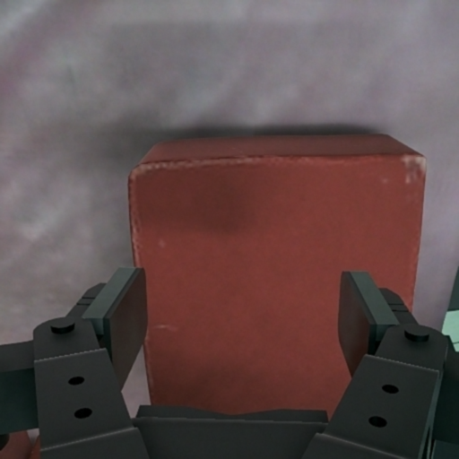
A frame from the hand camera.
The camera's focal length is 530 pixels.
How far ahead of the fingertips is the surface at (x=412, y=292), measured along the gripper's pointing direction? (in mm)
=> 76 millimeters
What's the forward offset of the surface at (x=203, y=307) from the fingertips along the tool axis? (in mm)
=> 74 millimeters
is it lined up with the surface at (x=203, y=307) within 50 millimeters or not
Reply YES or NO.
=> YES
Is the surface at (x=412, y=292) rightward of where the gripper currently is? Reply YES or NO.
=> YES
